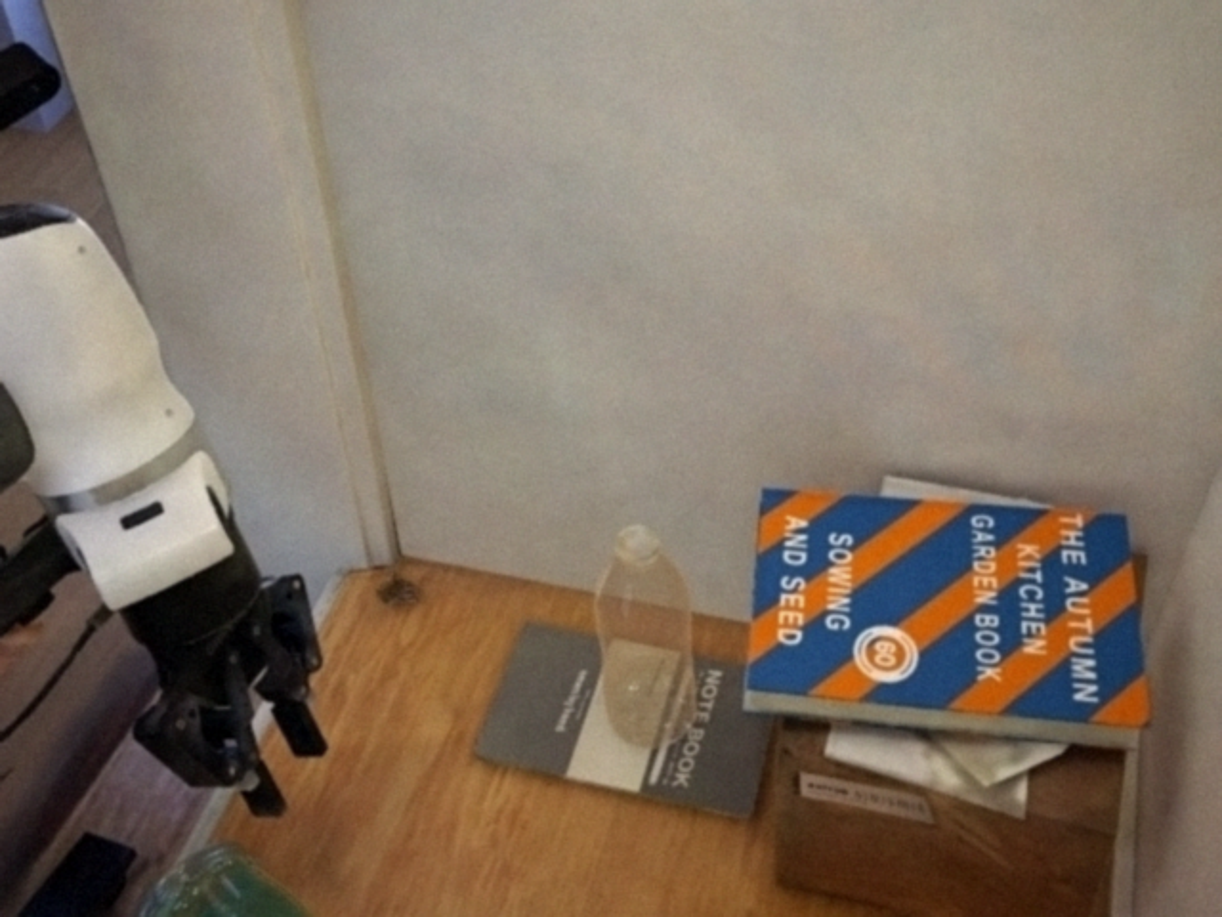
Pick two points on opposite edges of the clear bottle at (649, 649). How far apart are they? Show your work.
Physical size: about 6.2 cm
Endpoints: (601, 652), (691, 647)
Size in the image = sqrt((691 - 601)^2 + (652 - 647)^2) = 90 px
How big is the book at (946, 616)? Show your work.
Physical size: about 23.2 cm
Endpoints: (752, 600), (1139, 633)
Size in the image = sqrt((1139 - 752)^2 + (633 - 600)^2) = 388 px
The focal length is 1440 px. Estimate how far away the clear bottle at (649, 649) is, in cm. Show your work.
Depth = focal length * physical size / size in the image = 1440 * 6.2 / 90 = 99.2 cm
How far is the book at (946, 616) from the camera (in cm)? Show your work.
Depth = focal length * physical size / size in the image = 1440 * 23.2 / 388 = 86.1 cm
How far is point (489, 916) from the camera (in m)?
0.984
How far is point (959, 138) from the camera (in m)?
0.806
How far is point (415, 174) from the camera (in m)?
0.926
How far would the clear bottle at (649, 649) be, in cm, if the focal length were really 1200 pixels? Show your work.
Depth = focal length * physical size / size in the image = 1200 * 6.2 / 90 = 82.7 cm
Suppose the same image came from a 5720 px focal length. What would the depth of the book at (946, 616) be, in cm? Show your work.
Depth = focal length * physical size / size in the image = 5720 * 23.2 / 388 = 342.0 cm
